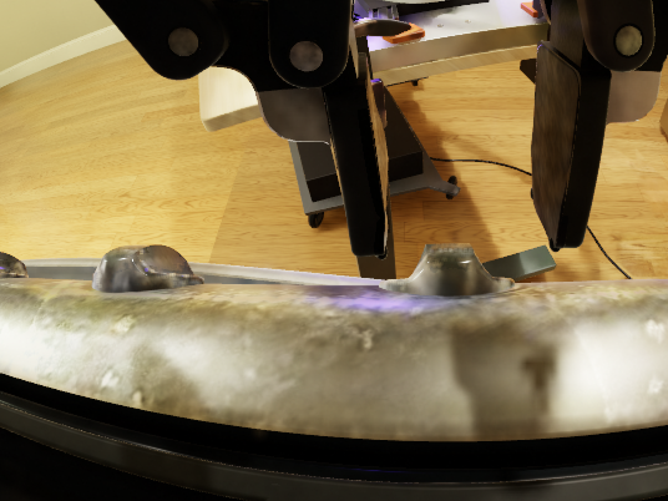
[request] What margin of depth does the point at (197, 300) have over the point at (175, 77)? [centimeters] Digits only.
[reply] 7.7
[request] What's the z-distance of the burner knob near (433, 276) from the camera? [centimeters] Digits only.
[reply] 13.2
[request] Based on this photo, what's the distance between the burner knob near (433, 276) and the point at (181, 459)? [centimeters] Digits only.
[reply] 9.0
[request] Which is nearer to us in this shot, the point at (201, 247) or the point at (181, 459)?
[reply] point at (181, 459)
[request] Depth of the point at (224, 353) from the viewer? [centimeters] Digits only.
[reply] 11.8
